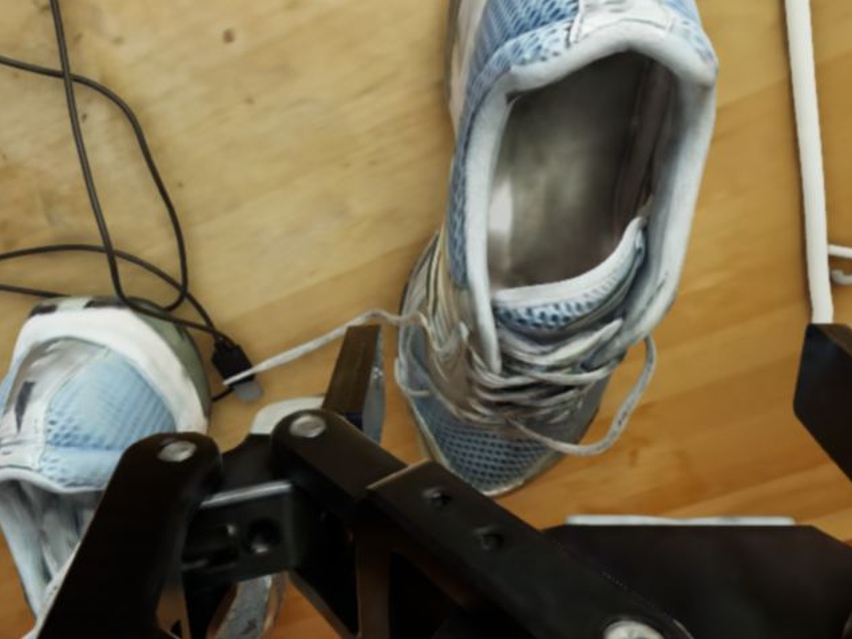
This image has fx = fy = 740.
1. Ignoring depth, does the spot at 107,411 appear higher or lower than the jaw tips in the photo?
lower
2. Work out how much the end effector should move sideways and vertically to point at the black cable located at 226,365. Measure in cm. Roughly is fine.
left: 14, then down: 10
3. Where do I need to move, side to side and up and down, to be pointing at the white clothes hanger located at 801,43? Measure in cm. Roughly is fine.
right: 10, then up: 6
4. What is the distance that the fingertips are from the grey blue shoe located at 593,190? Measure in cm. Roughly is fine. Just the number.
14
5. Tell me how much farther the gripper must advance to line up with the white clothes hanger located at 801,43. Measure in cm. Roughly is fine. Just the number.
14
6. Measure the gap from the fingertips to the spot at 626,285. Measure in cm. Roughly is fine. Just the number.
7
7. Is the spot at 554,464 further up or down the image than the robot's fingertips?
down
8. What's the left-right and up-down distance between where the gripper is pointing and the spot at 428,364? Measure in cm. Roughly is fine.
left: 3, then down: 7
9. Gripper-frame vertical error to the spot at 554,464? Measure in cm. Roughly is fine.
down: 13
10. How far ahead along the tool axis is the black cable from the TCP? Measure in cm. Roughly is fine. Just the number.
17
